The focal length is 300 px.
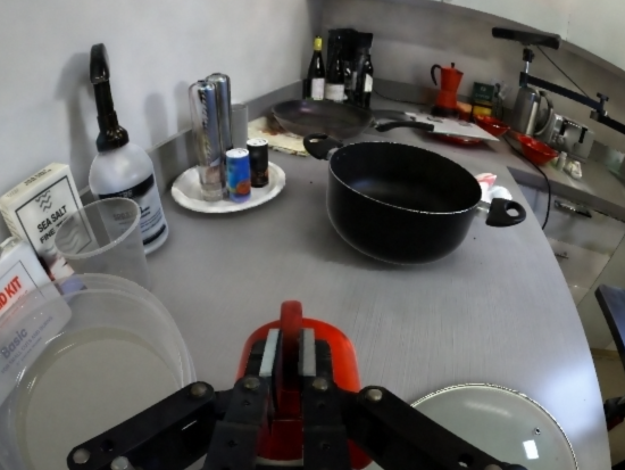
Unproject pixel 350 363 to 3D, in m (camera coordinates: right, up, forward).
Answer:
(0.023, -0.077, 0.170)

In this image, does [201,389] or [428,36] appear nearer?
[201,389]

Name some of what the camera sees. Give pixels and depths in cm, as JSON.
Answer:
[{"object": "red bowl", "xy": [528, 147], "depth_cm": 83.8}, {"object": "small clear container", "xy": [77, 238], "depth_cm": 31.4}, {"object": "frying pan", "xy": [303, 112], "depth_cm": 98.2}, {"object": "black pot", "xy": [407, 223], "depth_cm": 36.2}, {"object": "white plate", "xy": [183, 183], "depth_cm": 57.1}, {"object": "spray bottle", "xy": [113, 173], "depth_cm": 32.9}]

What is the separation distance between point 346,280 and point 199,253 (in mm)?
216

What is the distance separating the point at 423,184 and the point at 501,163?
0.475 meters

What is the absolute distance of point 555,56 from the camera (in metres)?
0.944

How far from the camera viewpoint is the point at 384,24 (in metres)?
1.162

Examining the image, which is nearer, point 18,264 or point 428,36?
point 18,264

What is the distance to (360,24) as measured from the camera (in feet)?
3.919

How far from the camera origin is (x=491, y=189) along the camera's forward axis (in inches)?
22.66

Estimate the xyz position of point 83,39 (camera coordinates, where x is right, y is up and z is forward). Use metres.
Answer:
(-0.332, 0.284, 0.287)

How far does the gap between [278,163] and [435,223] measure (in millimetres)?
429

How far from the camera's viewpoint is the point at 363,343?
32.4cm

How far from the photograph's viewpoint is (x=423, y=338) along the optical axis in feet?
1.077

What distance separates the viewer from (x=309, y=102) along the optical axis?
0.987 m

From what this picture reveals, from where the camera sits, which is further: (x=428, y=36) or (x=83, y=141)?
(x=428, y=36)

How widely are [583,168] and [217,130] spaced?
142.9 centimetres

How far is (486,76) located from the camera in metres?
1.146
